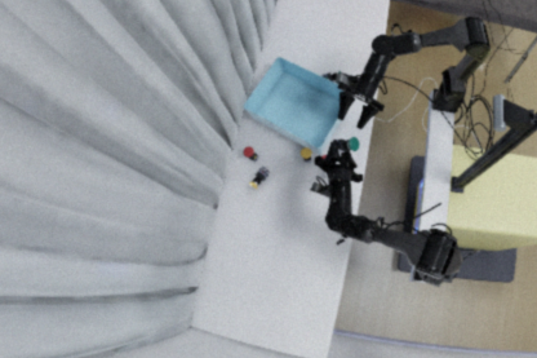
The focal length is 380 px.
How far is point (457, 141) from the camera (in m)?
2.012
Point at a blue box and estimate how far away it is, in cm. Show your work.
Position in the image: (302, 111)
Edges: (259, 81), (338, 125)
Span in the image = sqrt((338 - 259)^2 + (125 - 81)^2) = 90 px
Physical span ≈ 32.5 cm
Depth = focal length * physical span / span in the image = 380 * 32.5 / 90 = 137.2 cm
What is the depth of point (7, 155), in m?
0.374
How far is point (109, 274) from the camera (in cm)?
62.4
